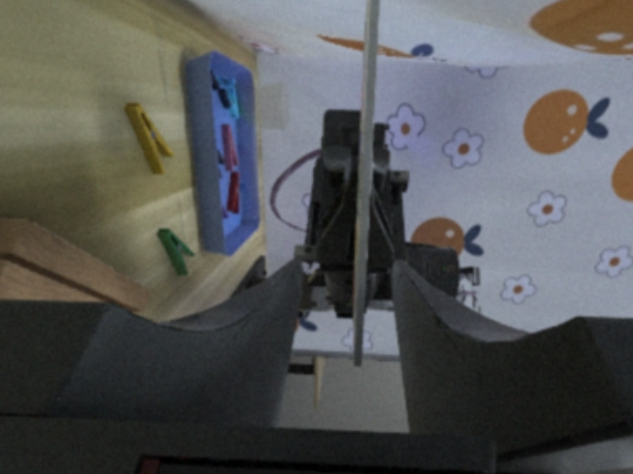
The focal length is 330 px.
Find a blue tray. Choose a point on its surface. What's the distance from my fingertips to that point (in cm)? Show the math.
Where the fingertips would meet: at (346, 255), depth: about 14.4 cm
Blue tray: at (214, 231), depth: about 47.1 cm
Forward = object depth - fingertip depth = 47.1 - 14.4 = 32.7 cm
Right of the fingertips: about -18.1 cm
Down from the fingertips: about -2.7 cm
Total distance = sqrt(forward^2 + right^2 + down^2) = sqrt(32.7^2 + (-18.1)^2 + (-2.7)^2) = 37.5 cm
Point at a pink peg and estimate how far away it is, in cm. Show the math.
Position in the image: (227, 156)
Edges: (225, 124), (232, 170)
Size in the image = sqrt((232 - 225)^2 + (170 - 124)^2) = 47 px
Real size: about 7.1 cm
Distance from the camera = focal length * real size / size in the image = 330 * 7.1 / 47 = 49.9 cm
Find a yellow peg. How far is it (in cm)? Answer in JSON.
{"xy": [151, 141], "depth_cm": 33.4}
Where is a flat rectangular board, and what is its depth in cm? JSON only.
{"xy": [372, 32], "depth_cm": 10.7}
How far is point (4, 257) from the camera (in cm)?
19.7
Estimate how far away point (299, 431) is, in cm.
2.8
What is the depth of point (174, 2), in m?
0.384
